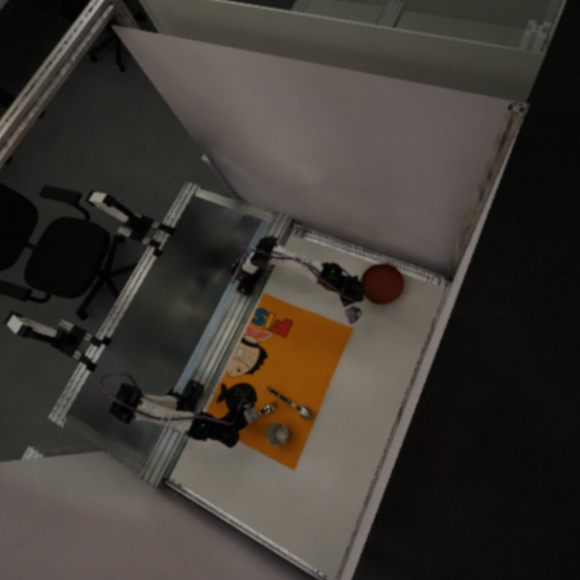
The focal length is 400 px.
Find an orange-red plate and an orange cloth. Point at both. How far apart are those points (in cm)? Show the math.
Orange-red plate: pixel (378, 291), depth ≈ 164.4 cm
Orange cloth: pixel (313, 352), depth ≈ 161.2 cm
Offset in the image plane ≈ 36.0 cm
Depth offset = 164.4 − 161.2 = 3.2 cm
Straight-line distance = √(offset in the image plane² + depth offset²) = √(36.0² + 3.2²) = 36.1 cm
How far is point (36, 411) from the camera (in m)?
2.611
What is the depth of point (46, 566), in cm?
90.2
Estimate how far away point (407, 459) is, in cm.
210.3
